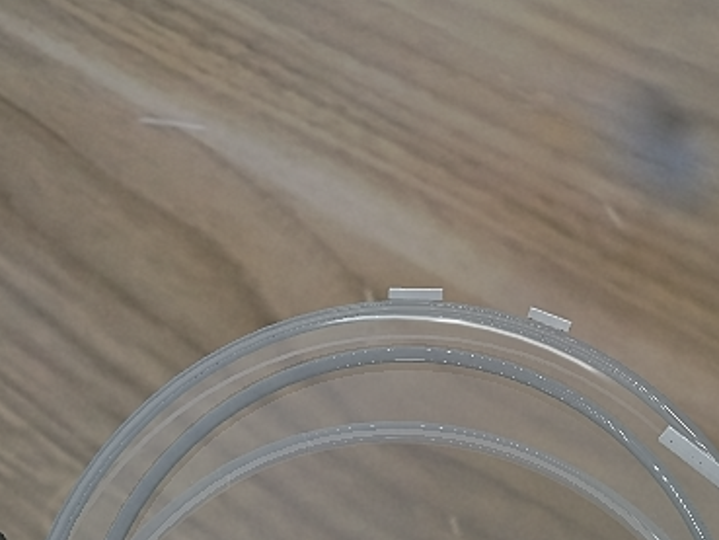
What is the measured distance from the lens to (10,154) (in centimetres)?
26.1

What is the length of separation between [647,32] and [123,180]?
0.118 m

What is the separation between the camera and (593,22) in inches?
10.91

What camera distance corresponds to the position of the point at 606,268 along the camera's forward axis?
24.3 cm

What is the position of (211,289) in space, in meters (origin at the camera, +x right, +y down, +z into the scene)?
(-0.028, 0.004, 0.242)

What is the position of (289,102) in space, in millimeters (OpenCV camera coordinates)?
(-15, -36, 267)

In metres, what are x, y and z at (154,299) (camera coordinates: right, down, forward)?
(-0.039, 0.006, 0.241)

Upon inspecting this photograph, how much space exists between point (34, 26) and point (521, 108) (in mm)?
109

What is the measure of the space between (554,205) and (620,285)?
0.022 metres

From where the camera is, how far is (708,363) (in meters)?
0.231

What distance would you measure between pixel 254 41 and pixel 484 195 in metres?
0.064

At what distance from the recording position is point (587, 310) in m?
0.238

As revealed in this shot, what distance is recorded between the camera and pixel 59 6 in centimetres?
28.3

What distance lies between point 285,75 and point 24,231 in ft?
0.210

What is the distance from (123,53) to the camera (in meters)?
0.275

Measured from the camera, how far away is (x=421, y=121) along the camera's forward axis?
26.3 cm

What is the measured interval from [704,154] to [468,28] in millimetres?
59

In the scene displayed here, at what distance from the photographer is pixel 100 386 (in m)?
0.232
